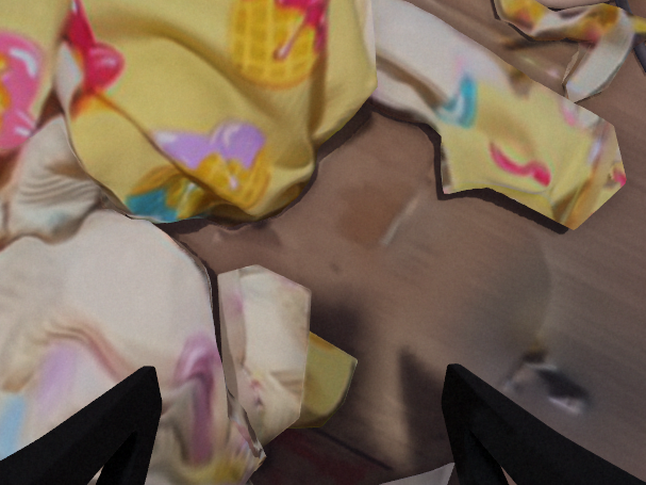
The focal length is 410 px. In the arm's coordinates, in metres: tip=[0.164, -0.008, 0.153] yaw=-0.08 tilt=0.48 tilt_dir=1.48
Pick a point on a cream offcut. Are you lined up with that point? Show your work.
Cream offcut: at (263, 317)
Going straight down, the gripper lands at: (301, 320)
Error right in the picture ~ -0.018 m
Error up in the picture ~ 0.002 m
Picture right, in the arm's axes = (cos(yaw), sin(yaw)) = (cos(-0.08), sin(-0.08)) = (0.997, -0.080)
Picture up, in the arm's axes = (-sin(yaw), cos(yaw)) = (0.080, 0.997)
Move = error right * picture right + error up * picture up = -0.018 * (0.997, -0.080) + 0.002 * (0.080, 0.997) = (-0.018, 0.003) m
Goal = tip + move = (0.164, -0.008) + (-0.018, 0.003) = (0.146, -0.005) m
Distance to move = sqrt((-0.018)**2 + 0.003**2) = 0.018 m
Lined up (within 0.02 m)? 0.018 < 0.02, so yes
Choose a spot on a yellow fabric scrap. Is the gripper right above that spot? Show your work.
Yellow fabric scrap: at (552, 133)
Going straight down, the gripper lands at: (301, 320)
Error right in the picture ~ 0.114 m
Error up in the picture ~ 0.084 m
Picture right, in the arm's axes = (cos(yaw), sin(yaw)) = (cos(-0.08), sin(-0.08)) = (0.997, -0.080)
Picture up, in the arm's axes = (-sin(yaw), cos(yaw)) = (0.080, 0.997)
Move = error right * picture right + error up * picture up = 0.114 * (0.997, -0.080) + 0.084 * (0.080, 0.997) = (0.120, 0.075) m
Goal = tip + move = (0.164, -0.008) + (0.120, 0.075) = (0.284, 0.067) m
Distance to move = sqrt(0.120**2 + 0.075**2) = 0.142 m
Lined up (within 0.02 m)? 0.142 >= 0.02, so no
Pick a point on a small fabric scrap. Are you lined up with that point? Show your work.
Small fabric scrap: at (598, 34)
Going straight down, the gripper lands at: (301, 320)
Error right in the picture ~ 0.154 m
Error up in the picture ~ 0.143 m
Picture right, in the arm's axes = (cos(yaw), sin(yaw)) = (cos(-0.08), sin(-0.08)) = (0.997, -0.080)
Picture up, in the arm's axes = (-sin(yaw), cos(yaw)) = (0.080, 0.997)
Move = error right * picture right + error up * picture up = 0.154 * (0.997, -0.080) + 0.143 * (0.080, 0.997) = (0.165, 0.130) m
Goal = tip + move = (0.164, -0.008) + (0.165, 0.130) = (0.329, 0.122) m
Distance to move = sqrt(0.165**2 + 0.130**2) = 0.210 m
Lined up (within 0.02 m)? 0.210 >= 0.02, so no
